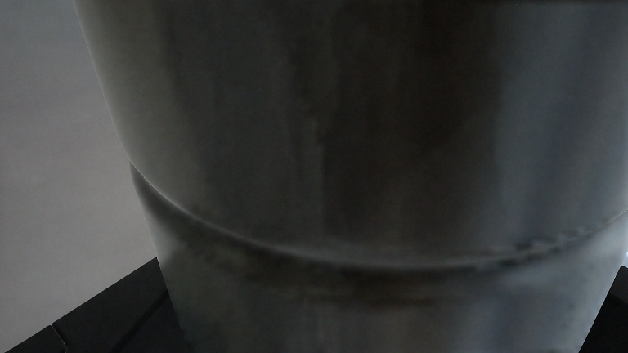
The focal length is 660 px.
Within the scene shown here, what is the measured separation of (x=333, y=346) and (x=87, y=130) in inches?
8.64

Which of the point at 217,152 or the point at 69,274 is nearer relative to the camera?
the point at 217,152

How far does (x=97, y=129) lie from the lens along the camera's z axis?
25.9 centimetres

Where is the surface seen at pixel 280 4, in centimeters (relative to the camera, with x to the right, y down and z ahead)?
(-0.2, -1.0, 3.9)

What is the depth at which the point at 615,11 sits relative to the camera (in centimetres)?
4.0

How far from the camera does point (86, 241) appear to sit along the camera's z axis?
221 millimetres

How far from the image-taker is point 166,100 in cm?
4.9

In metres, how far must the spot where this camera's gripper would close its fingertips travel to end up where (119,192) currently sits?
0.15

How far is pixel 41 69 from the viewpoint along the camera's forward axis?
274 millimetres

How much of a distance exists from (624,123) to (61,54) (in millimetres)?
275

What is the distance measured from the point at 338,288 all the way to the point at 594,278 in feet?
0.08

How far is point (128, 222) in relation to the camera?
9.10 inches

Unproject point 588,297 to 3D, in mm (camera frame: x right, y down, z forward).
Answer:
(26, 11, 63)

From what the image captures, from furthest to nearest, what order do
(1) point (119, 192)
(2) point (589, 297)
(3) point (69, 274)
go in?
(1) point (119, 192)
(3) point (69, 274)
(2) point (589, 297)

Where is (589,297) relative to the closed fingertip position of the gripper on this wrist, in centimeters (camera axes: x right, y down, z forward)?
(2.0, -0.4, -5.0)

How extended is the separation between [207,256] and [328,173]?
1.8cm

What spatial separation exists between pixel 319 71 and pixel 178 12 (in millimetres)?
10

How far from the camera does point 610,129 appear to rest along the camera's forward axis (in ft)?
0.15

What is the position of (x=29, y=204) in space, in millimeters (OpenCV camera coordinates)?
(-96, 10, 225)

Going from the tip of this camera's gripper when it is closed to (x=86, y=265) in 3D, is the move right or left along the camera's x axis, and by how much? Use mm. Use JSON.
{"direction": "left", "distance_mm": 79}

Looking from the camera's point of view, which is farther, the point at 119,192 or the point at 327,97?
the point at 119,192

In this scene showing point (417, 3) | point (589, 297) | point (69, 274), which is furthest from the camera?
point (69, 274)

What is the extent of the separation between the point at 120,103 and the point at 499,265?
0.112 ft

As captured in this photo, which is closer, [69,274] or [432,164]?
[432,164]

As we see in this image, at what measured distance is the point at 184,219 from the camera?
2.39 inches

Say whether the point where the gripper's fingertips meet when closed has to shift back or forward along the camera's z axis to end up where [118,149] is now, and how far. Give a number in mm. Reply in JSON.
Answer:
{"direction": "forward", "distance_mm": 142}

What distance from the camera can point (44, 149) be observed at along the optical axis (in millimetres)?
244
